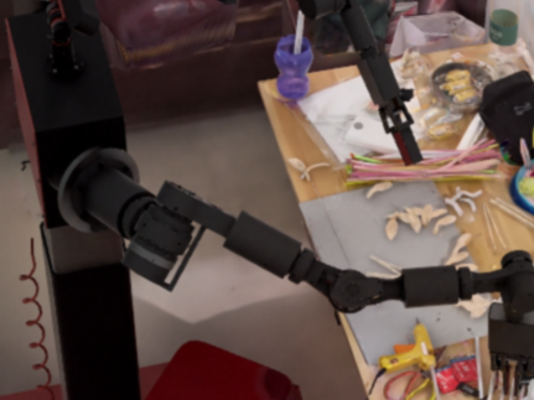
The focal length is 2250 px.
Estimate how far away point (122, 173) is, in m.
4.069
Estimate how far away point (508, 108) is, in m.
4.814
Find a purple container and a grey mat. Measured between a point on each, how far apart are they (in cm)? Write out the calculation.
Purple container: at (297, 68), depth: about 483.3 cm
Grey mat: at (351, 218), depth: about 466.8 cm
Gap across the image: about 33.7 cm
Depth gap = 483.3 - 466.8 = 16.5 cm
Distance = sqrt(gap across the image^2 + depth gap^2) = sqrt(33.7^2 + 16.5^2) = 37.5 cm
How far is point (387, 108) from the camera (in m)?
4.468
